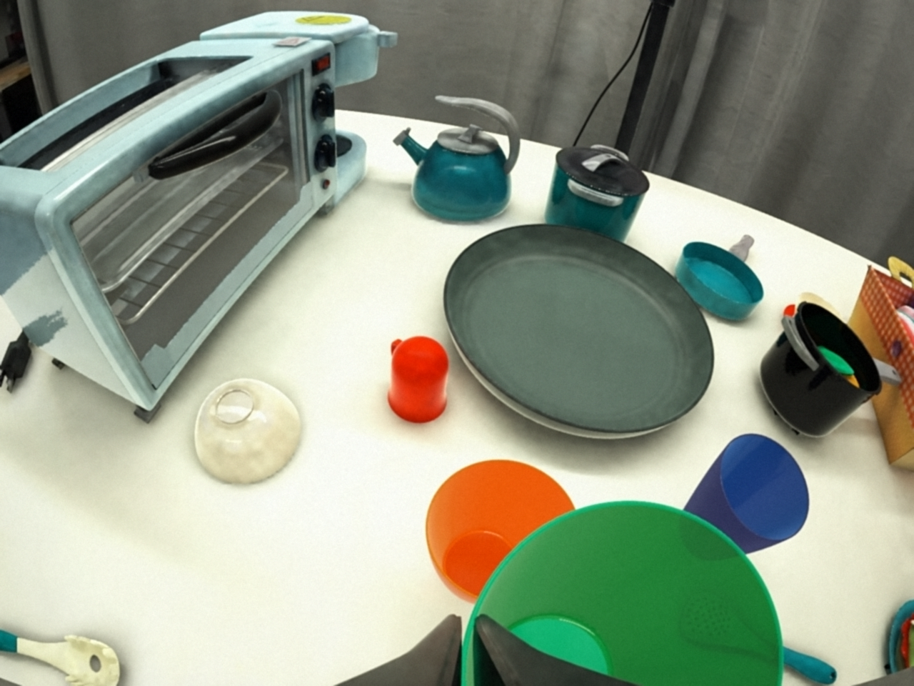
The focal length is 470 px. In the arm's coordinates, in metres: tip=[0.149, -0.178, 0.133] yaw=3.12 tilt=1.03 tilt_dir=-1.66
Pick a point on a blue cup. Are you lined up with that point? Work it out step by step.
Blue cup: pixel (775, 509)
Where the gripper would land, going straight down: (425, 662)
Offset right in the picture ≈ 0.240 m
Offset up in the picture ≈ 0.073 m
Picture right, in the arm's axes = (cos(yaw), sin(yaw)) = (cos(3.12), sin(3.12)) = (-1.000, 0.022)
Picture up, in the arm's axes = (-sin(yaw), cos(yaw)) = (-0.022, -1.000)
Move = offset right × picture right + offset up × picture up = 0.240 × (-1.000, 0.022) + 0.073 × (-0.022, -1.000) = (-0.242, -0.068) m
Goal = tip + move = (0.149, -0.178) + (-0.242, -0.068) = (-0.093, -0.246) m
Distance to move = √((-0.242)² + (-0.068)²) = 0.251 m
Lined up (within 0.02 m)? 0.251 ≥ 0.02, so no
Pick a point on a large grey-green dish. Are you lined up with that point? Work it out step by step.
Large grey-green dish: pixel (580, 308)
Where the gripper would land, going straight down: (425, 662)
Offset right in the picture ≈ 0.138 m
Offset up in the picture ≈ 0.301 m
Picture right, in the arm's axes = (cos(yaw), sin(yaw)) = (cos(3.12), sin(3.12)) = (-1.000, 0.022)
Picture up, in the arm's axes = (-sin(yaw), cos(yaw)) = (-0.022, -1.000)
Move = offset right × picture right + offset up × picture up = 0.138 × (-1.000, 0.022) + 0.301 × (-0.022, -1.000) = (-0.145, -0.298) m
Goal = tip + move = (0.149, -0.178) + (-0.145, -0.298) = (0.004, -0.476) m
Distance to move = √((-0.145)² + (-0.298)²) = 0.331 m
Lined up (within 0.02 m)? 0.331 ≥ 0.02, so no
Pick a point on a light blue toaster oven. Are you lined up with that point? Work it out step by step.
Light blue toaster oven: pixel (111, 229)
Where the gripper would land, going straight down: (425, 662)
Offset right in the picture ≈ -0.197 m
Offset up in the picture ≈ 0.177 m
Picture right, in the arm's axes = (cos(yaw), sin(yaw)) = (cos(3.12), sin(3.12)) = (-1.000, 0.022)
Picture up, in the arm's axes = (-sin(yaw), cos(yaw)) = (-0.022, -1.000)
Move = offset right × picture right + offset up × picture up = -0.197 × (-1.000, 0.022) + 0.177 × (-0.022, -1.000) = (0.193, -0.181) m
Goal = tip + move = (0.149, -0.178) + (0.193, -0.181) = (0.342, -0.359) m
Distance to move = √(0.193² + (-0.181)²) = 0.265 m
Lined up (within 0.02 m)? 0.265 ≥ 0.02, so no
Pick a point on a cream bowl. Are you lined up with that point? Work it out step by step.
Cream bowl: pixel (237, 441)
Where the gripper would land, going straight down: (425, 662)
Offset right in the picture ≈ -0.129 m
Offset up in the picture ≈ 0.125 m
Picture right, in the arm's axes = (cos(yaw), sin(yaw)) = (cos(3.12), sin(3.12)) = (-1.000, 0.022)
Picture up, in the arm's axes = (-sin(yaw), cos(yaw)) = (-0.022, -1.000)
Move = offset right × picture right + offset up × picture up = -0.129 × (-1.000, 0.022) + 0.125 × (-0.022, -1.000) = (0.126, -0.128) m
Goal = tip + move = (0.149, -0.178) + (0.126, -0.128) = (0.275, -0.306) m
Distance to move = √(0.126² + (-0.128)²) = 0.180 m
Lined up (within 0.02 m)? 0.180 ≥ 0.02, so no
